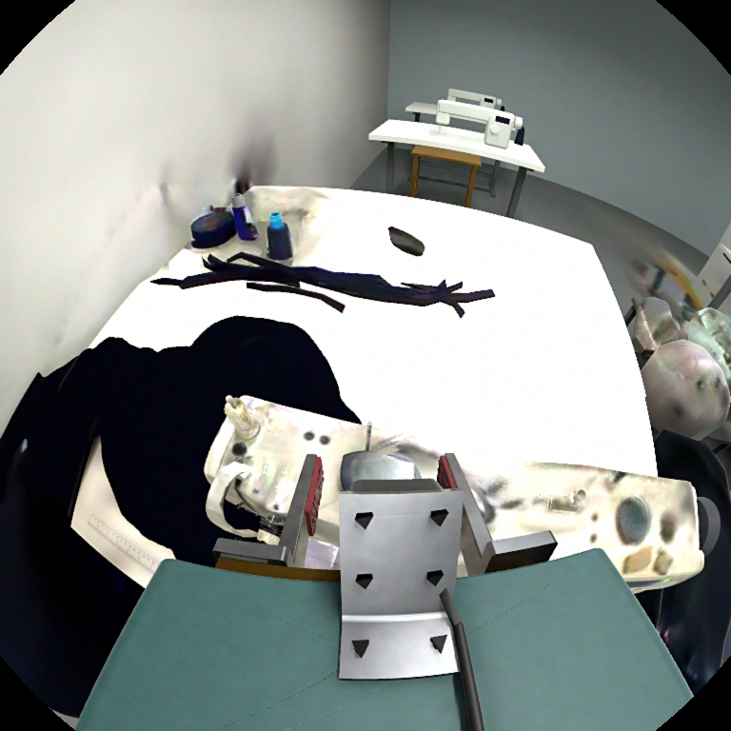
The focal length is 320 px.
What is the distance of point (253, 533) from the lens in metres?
0.224

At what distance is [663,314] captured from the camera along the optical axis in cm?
94.2

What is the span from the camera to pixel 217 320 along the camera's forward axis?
0.588 m

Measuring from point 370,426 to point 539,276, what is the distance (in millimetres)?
708

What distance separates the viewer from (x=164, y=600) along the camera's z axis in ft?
0.197

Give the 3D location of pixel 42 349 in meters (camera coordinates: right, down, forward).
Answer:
(-0.835, -0.041, 0.529)

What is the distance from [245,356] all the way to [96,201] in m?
0.691

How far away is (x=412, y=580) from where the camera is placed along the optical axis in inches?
2.45

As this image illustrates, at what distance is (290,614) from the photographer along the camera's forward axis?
0.210 ft

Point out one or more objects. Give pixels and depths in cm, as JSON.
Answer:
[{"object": "dark navy container", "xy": [209, 224], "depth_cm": 70.4}, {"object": "dark offcut", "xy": [404, 240], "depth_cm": 74.0}, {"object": "loose black strip", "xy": [281, 287], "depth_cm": 63.4}, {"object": "blue thread cone", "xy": [247, 230], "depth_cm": 72.8}, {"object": "ribbed sewing machine knob", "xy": [246, 430], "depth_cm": 20.7}, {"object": "dark thread cone", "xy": [282, 248], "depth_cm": 67.5}]

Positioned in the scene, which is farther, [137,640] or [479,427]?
[479,427]

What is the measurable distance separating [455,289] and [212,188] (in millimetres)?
1044

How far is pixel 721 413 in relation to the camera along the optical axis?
1.886ft

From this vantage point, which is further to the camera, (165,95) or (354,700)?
(165,95)

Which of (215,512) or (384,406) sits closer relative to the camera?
(215,512)

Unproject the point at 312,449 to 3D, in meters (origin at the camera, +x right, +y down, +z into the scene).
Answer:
(-0.036, 0.057, 0.211)

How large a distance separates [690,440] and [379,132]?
1909 millimetres

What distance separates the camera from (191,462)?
41.1 centimetres
